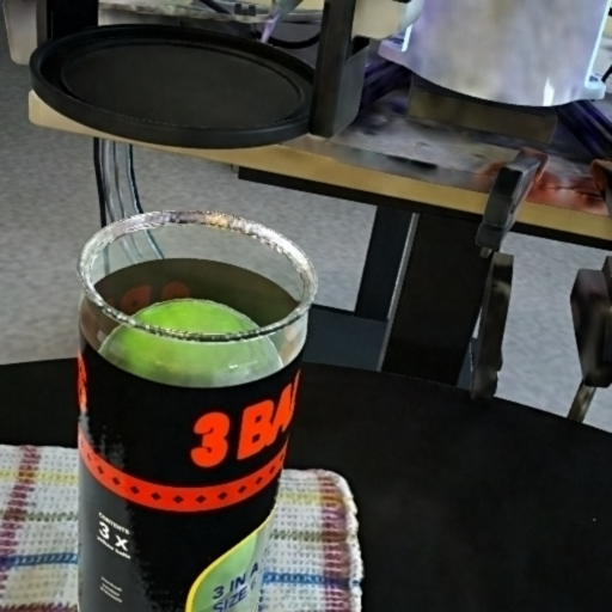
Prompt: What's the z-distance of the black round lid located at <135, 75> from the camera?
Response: About 9.4 inches

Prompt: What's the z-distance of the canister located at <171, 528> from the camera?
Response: About 11.1 inches

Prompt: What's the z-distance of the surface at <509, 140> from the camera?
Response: About 26.9 inches

